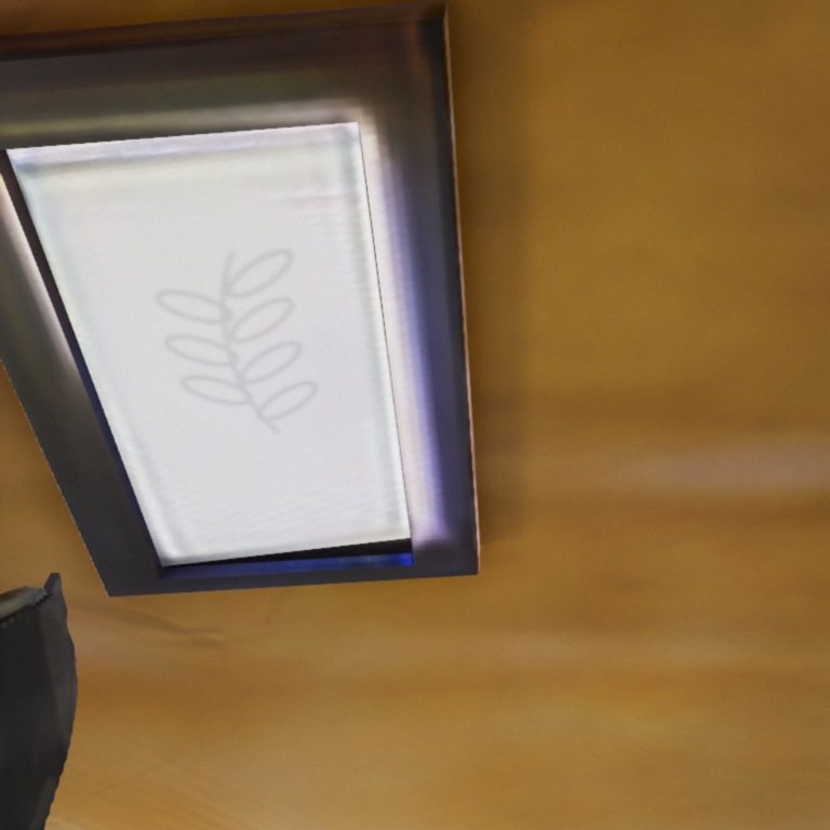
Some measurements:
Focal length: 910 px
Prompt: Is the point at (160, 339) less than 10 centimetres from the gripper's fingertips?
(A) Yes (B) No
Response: (B) No

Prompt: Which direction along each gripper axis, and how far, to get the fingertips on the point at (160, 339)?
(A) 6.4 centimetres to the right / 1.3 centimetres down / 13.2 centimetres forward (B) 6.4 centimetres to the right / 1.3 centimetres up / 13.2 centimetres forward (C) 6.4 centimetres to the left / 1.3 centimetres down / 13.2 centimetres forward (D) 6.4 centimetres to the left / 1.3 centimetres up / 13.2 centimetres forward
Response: (C) 6.4 centimetres to the left / 1.3 centimetres down / 13.2 centimetres forward

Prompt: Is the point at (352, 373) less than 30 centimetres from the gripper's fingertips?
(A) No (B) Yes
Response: (B) Yes

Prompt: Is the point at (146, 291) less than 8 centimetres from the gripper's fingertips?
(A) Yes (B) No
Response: (B) No

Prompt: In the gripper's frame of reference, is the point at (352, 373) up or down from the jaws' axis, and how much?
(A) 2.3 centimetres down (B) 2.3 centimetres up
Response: (A) 2.3 centimetres down

